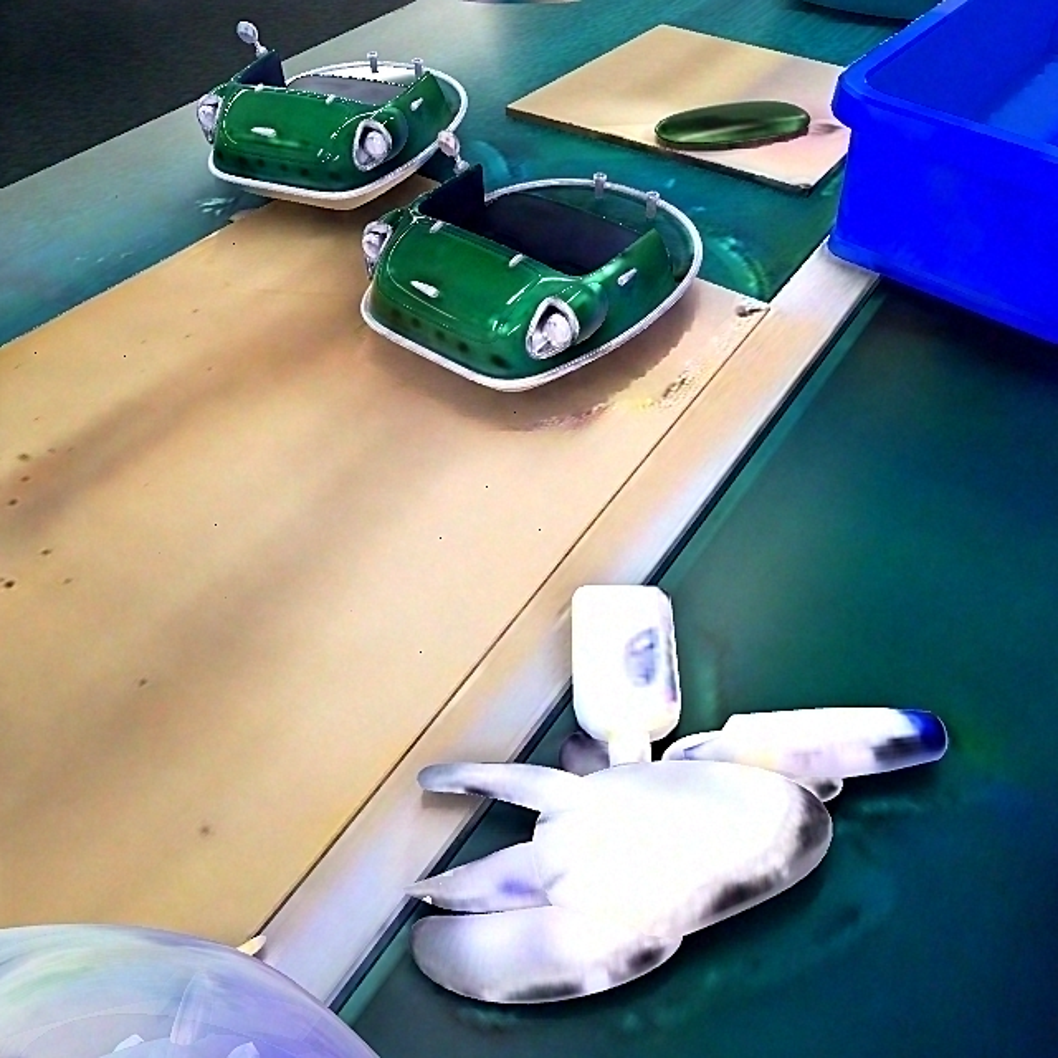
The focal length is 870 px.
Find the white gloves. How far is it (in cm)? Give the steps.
Pixel: (632, 881)
Endpoints: (453, 869), (816, 864)
Size in pixels = sqrt((816 - 453)^2 + (869 - 864)^2) = 363 px
Actual size: about 11.0 cm
Depth = focal length * actual size / size in pixels = 870 * 11.0 / 363 = 26.4 cm
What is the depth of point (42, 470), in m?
0.386
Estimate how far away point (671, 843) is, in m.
0.259
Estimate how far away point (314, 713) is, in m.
0.304
